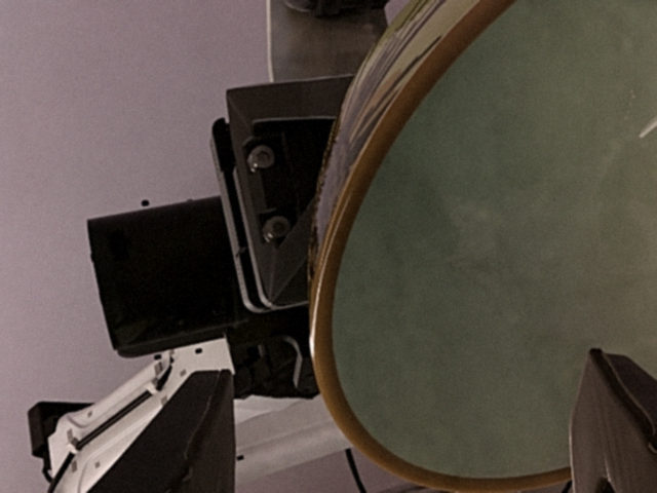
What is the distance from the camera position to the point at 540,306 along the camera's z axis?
181mm

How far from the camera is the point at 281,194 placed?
218mm

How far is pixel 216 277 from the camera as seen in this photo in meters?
0.31

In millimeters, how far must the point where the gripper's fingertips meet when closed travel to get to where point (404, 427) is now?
58

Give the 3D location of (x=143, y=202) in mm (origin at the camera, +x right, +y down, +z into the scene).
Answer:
(-80, -19, 327)

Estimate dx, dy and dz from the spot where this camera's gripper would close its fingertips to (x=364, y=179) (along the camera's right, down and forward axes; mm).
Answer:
(-2, -29, 6)

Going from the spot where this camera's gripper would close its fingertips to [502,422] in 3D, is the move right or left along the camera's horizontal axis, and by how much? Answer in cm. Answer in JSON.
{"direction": "right", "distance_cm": 3.2}

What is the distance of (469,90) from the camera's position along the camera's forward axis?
0.16 meters

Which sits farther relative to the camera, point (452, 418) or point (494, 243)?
point (494, 243)

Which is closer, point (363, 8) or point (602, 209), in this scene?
point (602, 209)

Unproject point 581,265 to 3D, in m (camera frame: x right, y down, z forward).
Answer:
(0.061, 0.005, 0.183)

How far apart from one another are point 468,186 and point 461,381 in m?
0.04

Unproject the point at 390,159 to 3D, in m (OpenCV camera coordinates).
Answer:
(0.013, -0.018, 0.161)

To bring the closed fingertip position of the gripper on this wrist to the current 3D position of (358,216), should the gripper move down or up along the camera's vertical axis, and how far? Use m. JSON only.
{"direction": "up", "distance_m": 0.027}

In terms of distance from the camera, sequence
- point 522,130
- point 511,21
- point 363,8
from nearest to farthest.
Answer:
point 511,21, point 522,130, point 363,8

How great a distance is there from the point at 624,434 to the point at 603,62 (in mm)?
113

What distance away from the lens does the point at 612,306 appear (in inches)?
7.07

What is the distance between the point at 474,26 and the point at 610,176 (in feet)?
0.34

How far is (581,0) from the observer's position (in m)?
0.15

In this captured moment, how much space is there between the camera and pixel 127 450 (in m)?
0.07

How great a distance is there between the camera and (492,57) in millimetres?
159

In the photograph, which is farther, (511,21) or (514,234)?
(514,234)

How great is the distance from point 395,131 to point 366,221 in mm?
64

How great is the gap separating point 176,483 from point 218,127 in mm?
196

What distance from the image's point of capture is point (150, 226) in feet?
1.01

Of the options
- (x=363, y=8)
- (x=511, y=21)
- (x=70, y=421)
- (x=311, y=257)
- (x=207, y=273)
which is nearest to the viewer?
(x=311, y=257)

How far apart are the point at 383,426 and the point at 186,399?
67 millimetres
